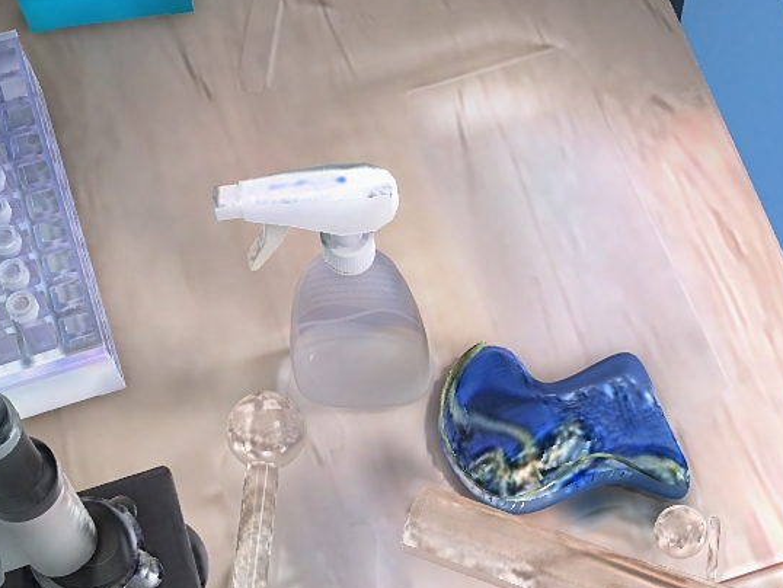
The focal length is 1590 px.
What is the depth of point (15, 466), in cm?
66.0
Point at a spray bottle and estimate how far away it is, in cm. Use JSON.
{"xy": [338, 358], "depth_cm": 91.8}
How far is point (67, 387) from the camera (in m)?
0.96
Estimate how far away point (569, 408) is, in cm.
94.6
